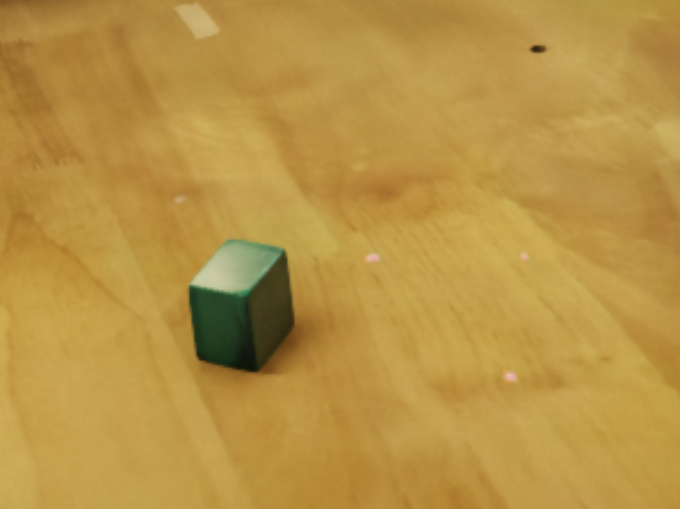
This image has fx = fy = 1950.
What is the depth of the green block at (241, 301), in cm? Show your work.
True size ≈ 4.7 cm
Endpoints: (241, 239), (241, 369)
Apparent size = 369 - 239 = 130 px
Distance = focal length * true size / apparent size = 1950 * 4.7 / 130 = 70.5 cm
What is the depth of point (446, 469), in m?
0.64
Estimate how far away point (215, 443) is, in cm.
65.7
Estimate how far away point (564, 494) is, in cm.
62.6
